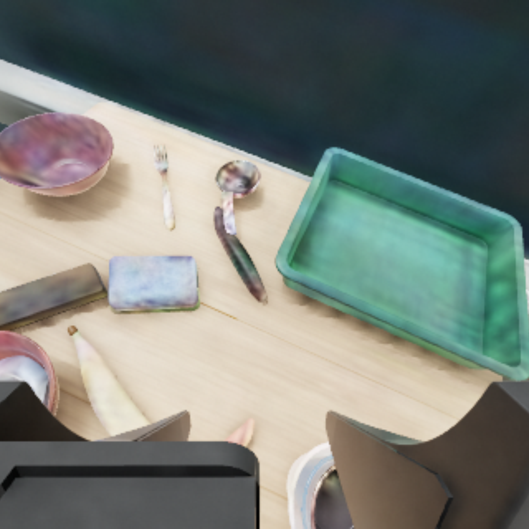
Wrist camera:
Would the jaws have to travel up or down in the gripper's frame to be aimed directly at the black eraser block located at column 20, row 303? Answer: down
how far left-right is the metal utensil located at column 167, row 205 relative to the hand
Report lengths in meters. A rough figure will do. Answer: 0.14 m left
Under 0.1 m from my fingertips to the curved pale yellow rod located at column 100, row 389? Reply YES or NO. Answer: NO
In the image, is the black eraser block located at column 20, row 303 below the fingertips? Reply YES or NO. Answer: NO
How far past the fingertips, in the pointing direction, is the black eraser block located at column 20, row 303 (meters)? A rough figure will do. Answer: 0.18 m
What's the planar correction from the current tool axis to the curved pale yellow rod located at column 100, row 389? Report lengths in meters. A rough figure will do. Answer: 0.17 m left, 0.11 m down
